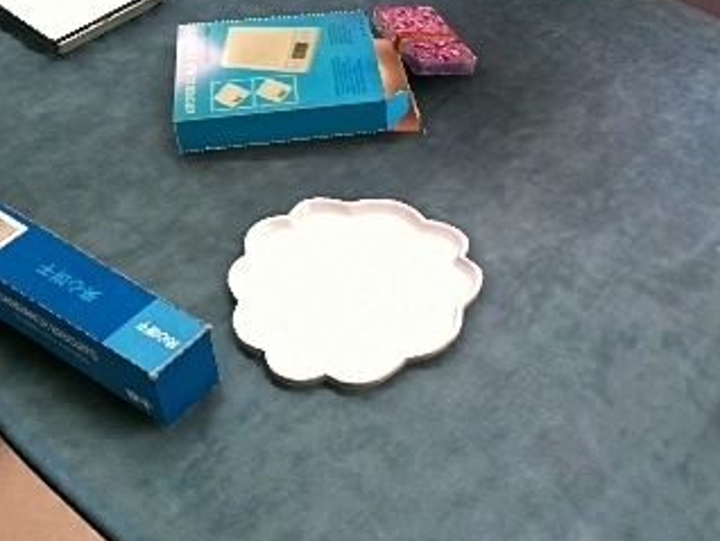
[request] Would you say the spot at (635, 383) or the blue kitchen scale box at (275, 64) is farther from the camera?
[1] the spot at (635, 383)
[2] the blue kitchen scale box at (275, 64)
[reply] 2
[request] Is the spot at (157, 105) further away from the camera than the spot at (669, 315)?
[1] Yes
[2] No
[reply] 1
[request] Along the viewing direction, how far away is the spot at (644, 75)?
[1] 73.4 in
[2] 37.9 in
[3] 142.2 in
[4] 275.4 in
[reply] 2
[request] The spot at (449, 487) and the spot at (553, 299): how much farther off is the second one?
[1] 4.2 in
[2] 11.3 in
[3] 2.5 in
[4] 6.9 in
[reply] 1
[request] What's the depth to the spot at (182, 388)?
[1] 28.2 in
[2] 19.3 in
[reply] 1
